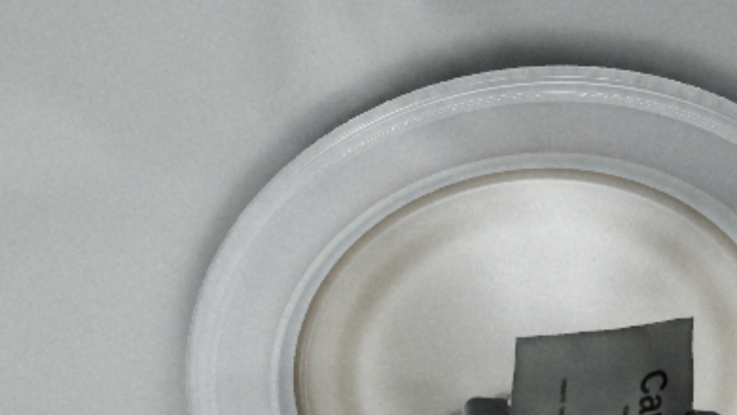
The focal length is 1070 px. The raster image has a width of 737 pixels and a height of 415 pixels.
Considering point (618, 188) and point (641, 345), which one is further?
point (618, 188)

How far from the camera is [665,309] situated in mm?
285

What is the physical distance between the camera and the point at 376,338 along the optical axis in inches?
11.51

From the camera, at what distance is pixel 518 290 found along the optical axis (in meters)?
0.28

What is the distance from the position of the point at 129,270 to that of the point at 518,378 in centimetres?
16.8

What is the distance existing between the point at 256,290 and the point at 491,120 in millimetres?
75

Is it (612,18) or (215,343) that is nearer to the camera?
(612,18)

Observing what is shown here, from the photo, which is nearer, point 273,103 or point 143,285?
point 273,103

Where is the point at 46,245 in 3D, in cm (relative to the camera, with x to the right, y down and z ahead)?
(-8.6, 1.0, 28.6)

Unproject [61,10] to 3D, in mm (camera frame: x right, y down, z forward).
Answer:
(-74, -47, 258)

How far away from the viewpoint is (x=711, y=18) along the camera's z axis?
0.830ft

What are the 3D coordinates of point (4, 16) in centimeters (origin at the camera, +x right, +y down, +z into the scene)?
(-8.8, -4.6, 25.9)

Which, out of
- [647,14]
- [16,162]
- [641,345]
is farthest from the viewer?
[16,162]

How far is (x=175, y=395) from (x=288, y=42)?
110 mm

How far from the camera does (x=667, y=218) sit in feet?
0.90

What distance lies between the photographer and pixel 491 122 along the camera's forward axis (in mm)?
255

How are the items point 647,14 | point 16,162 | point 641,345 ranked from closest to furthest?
point 641,345 → point 647,14 → point 16,162

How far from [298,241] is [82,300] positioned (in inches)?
2.63

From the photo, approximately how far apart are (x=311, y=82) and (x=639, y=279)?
10.0 centimetres

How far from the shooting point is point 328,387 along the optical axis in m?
0.30

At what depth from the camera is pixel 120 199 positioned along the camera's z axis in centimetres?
27.9

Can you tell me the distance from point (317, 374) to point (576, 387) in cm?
15.9

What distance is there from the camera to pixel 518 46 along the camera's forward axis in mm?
258
